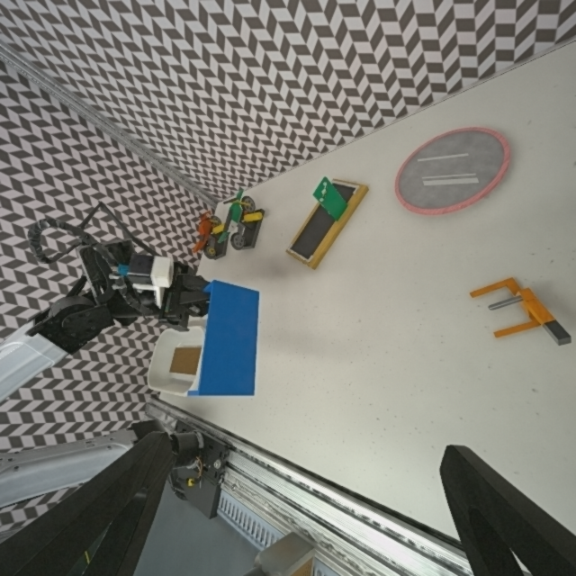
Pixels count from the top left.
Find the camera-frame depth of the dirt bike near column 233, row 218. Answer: 67.3cm
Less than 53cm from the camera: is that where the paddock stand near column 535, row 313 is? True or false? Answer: True
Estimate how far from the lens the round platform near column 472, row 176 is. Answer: 38.1cm
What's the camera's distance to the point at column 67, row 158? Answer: 66.3cm
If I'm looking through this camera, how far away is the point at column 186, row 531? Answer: 52.2cm
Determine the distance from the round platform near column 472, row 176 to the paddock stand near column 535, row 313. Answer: 22.7cm
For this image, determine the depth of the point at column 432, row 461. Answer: 31.6cm
